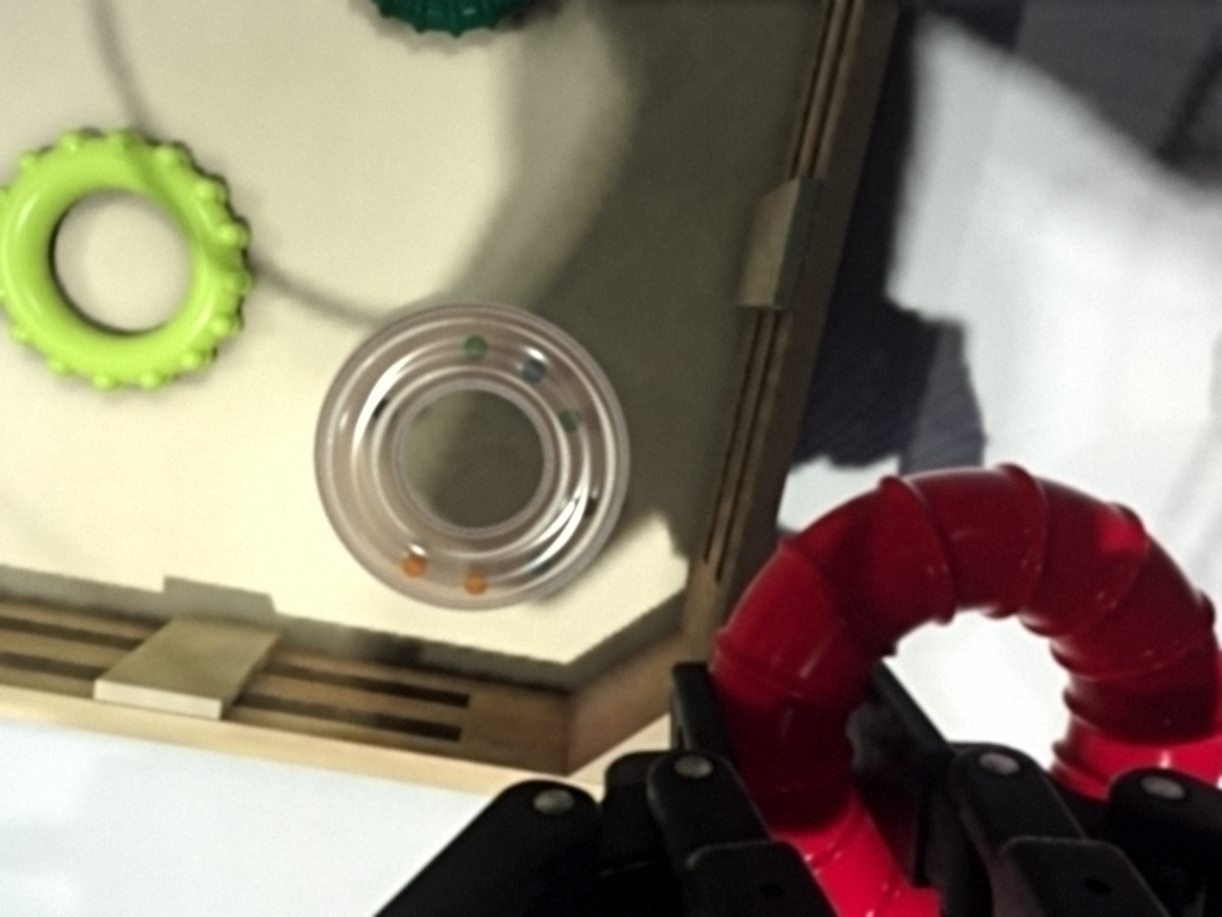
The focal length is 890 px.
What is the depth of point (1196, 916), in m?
0.110
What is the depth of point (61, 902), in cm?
27.7
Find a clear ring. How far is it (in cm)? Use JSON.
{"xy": [378, 393], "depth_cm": 22.9}
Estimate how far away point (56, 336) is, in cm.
23.3
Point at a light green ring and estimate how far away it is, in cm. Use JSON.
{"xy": [222, 264], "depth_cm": 23.2}
